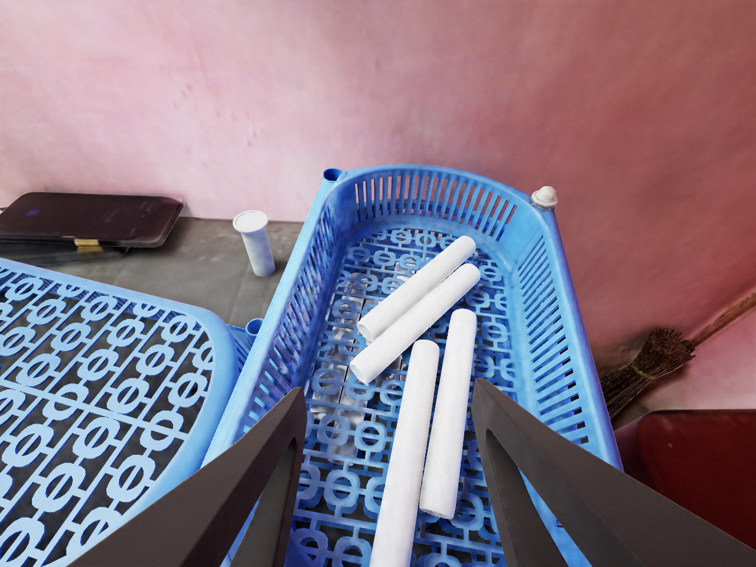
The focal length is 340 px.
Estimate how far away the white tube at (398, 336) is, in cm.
28.8
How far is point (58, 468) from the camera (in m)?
0.181
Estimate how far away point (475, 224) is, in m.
0.342
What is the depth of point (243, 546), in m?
0.084
